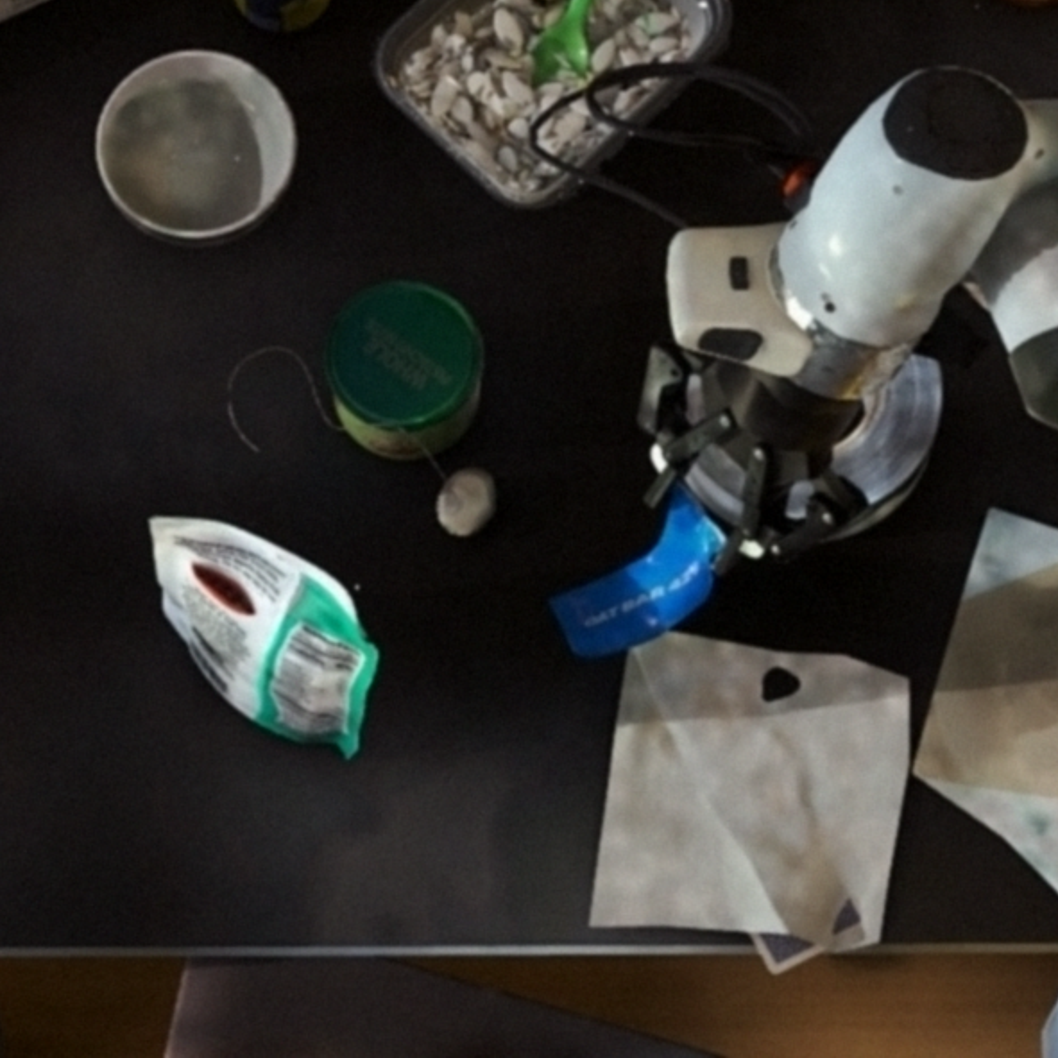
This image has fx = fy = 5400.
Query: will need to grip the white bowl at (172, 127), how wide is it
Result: 0.4 ft
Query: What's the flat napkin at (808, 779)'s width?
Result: 0.5 ft
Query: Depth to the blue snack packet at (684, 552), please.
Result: 9.5 ft
